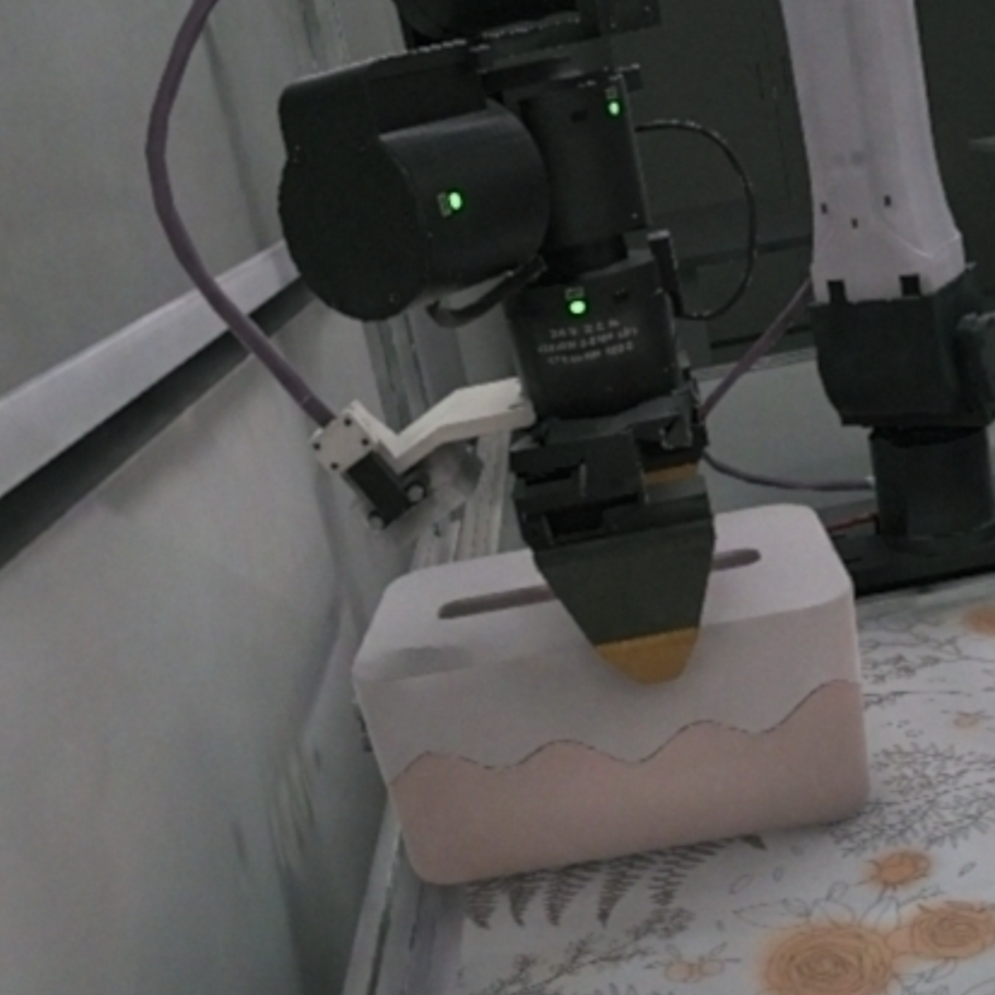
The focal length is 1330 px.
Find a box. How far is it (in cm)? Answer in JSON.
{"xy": [656, 810], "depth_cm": 49.6}
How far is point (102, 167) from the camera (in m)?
0.633
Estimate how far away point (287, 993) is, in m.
0.671
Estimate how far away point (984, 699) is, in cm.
56.8
